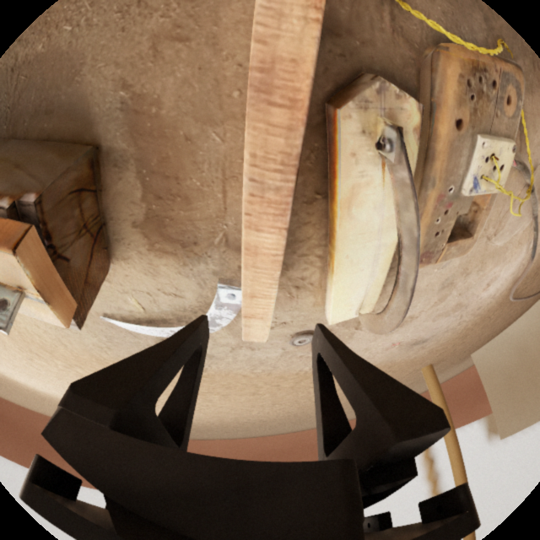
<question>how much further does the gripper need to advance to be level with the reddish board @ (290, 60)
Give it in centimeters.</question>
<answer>1.5 centimetres</answer>
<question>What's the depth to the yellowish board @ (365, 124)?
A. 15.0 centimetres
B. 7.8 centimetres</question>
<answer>A</answer>
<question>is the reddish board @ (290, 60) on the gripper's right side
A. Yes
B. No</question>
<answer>A</answer>
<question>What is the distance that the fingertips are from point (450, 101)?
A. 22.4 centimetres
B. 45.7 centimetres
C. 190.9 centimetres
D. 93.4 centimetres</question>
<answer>A</answer>
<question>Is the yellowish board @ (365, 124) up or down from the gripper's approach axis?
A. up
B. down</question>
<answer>A</answer>
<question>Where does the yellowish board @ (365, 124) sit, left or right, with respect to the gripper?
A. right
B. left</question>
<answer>A</answer>
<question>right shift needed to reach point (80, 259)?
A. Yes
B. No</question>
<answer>B</answer>
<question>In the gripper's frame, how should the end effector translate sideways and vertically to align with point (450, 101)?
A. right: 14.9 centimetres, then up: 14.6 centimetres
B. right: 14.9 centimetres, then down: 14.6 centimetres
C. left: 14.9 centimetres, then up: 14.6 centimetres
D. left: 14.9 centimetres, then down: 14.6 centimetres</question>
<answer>A</answer>
